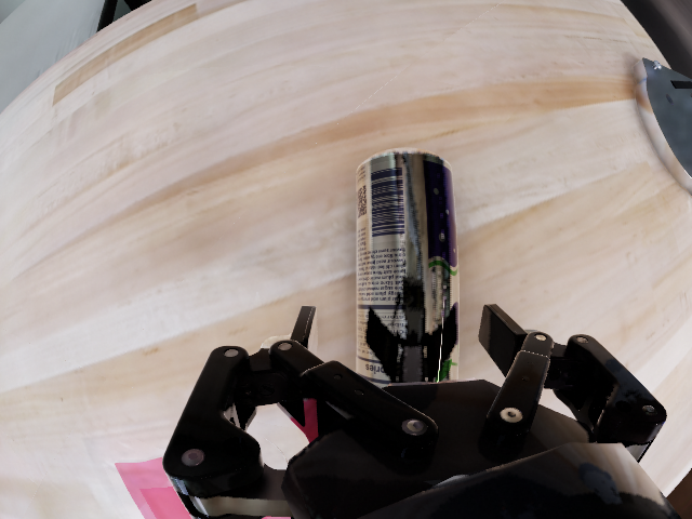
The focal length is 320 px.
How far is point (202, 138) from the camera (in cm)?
20.1
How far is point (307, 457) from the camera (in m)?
0.06
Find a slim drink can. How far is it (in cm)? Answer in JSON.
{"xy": [390, 231], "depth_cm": 14.2}
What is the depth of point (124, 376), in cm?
17.9
